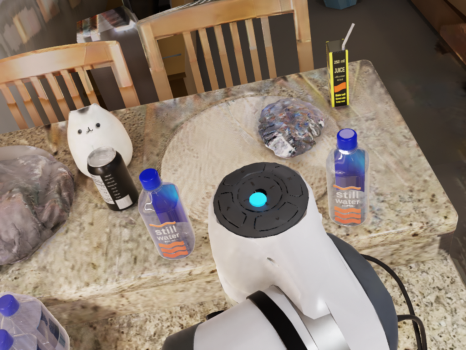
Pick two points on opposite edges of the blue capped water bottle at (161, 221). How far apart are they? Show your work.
Physical size ≈ 7.0 cm
Edges: (146, 227), (186, 212)
Size in the image = √((186 − 146)² + (227 − 212)²) = 43 px
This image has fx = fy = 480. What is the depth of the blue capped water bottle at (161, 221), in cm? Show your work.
Distance from the camera = focal length × physical size ÷ size in the image = 480 × 7.0 ÷ 43 = 78.1 cm
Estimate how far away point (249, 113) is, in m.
1.074
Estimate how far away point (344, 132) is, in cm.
70.0
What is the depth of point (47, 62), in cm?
128.6
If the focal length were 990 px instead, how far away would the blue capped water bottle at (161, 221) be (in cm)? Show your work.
Distance from the camera = focal length × physical size ÷ size in the image = 990 × 7.0 ÷ 43 = 161.2 cm
